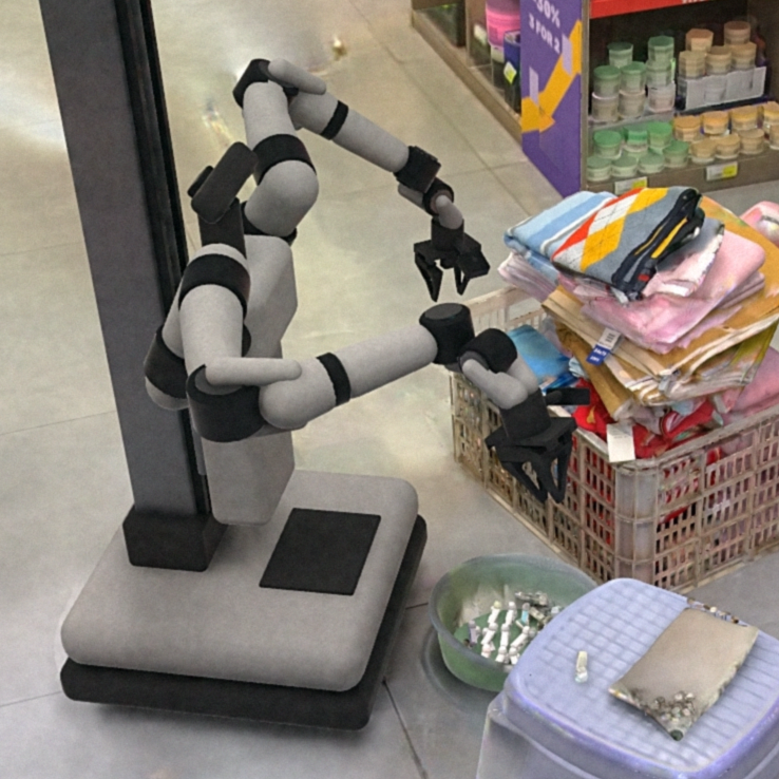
For a two-finger grasp, how wide is the argyle folded textile located at (637, 231) (meters)?
0.24 m
distance from the plastic basket located at (629, 512) to the beige tapered slab located at (700, 665) (meters)?
0.73 m
Please compare the plastic basket located at (629, 512) and the beige tapered slab located at (700, 665) and say which is nearer to the camera.
The beige tapered slab
